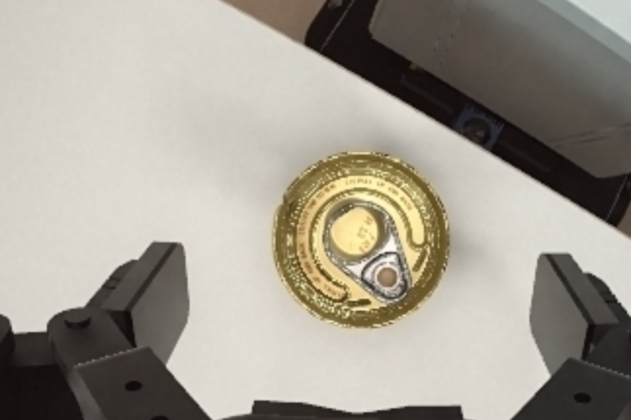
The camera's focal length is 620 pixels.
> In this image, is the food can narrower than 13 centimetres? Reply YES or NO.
YES
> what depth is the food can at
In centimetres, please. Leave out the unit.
18.1
